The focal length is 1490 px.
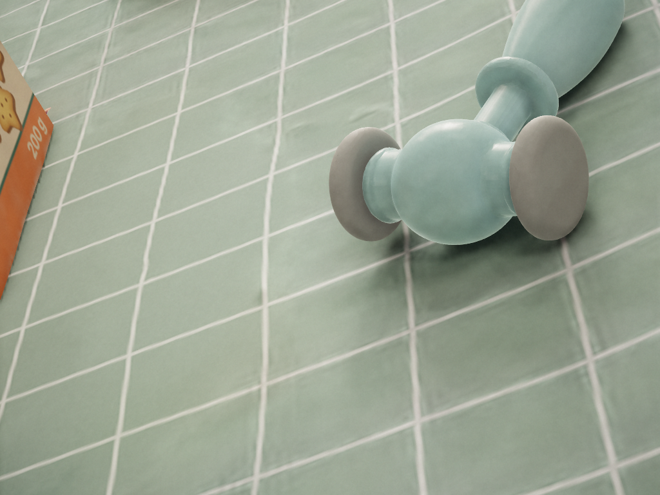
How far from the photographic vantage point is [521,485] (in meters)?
0.353

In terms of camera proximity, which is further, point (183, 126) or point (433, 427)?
point (183, 126)

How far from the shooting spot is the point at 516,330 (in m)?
0.398

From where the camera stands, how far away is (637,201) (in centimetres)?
41.4

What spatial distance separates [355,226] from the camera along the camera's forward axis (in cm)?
44.2

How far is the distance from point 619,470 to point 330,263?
14.7cm

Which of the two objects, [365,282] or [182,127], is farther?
[182,127]

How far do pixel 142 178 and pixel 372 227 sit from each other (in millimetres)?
151

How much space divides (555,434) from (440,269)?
0.087 meters

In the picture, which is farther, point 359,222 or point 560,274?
point 359,222

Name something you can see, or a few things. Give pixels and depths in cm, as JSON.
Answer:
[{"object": "blue toy hammer", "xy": [486, 178], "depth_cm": 41.3}]

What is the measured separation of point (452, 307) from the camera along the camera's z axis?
1.374ft

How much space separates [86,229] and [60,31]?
0.211m

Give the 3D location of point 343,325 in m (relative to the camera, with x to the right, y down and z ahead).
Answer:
(0.004, 0.023, 0.436)

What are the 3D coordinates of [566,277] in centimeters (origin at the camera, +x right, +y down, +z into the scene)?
(6.4, 0.8, 40.5)

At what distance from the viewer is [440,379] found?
397mm

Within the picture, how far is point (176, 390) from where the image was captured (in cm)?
44.7

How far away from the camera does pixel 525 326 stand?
0.398m
